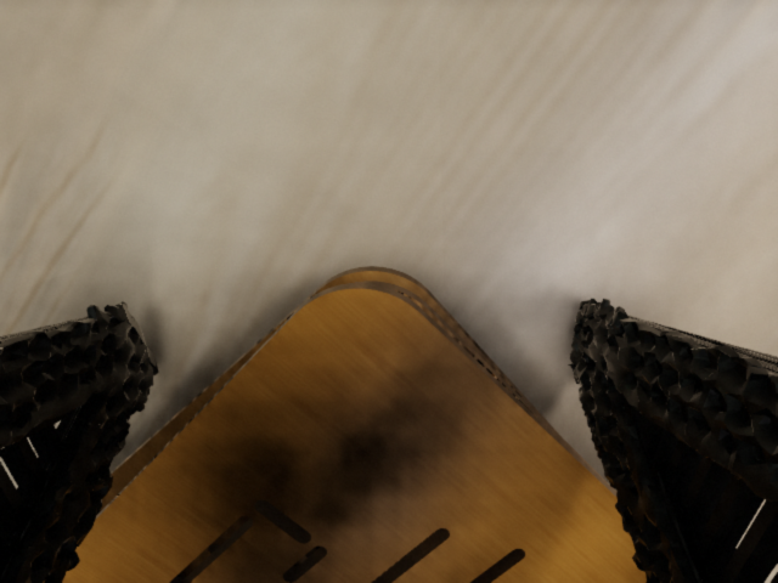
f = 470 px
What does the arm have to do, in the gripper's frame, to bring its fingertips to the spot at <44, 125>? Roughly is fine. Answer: Approximately 6 cm to the left, 4 cm up and 1 cm forward.
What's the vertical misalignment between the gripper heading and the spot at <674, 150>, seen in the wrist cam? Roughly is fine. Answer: Around 4 cm up, I think.
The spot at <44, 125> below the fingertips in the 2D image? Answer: No.
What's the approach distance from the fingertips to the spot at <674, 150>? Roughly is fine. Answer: The spot at <674, 150>: 1 cm.
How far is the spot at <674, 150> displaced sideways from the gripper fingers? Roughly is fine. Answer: Just about 6 cm to the right.
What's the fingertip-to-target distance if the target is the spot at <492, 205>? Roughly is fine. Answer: The fingertips are 4 cm from the spot at <492, 205>.
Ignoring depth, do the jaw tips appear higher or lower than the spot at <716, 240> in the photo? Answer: In the photo, the jaw tips appear lower than the spot at <716, 240>.
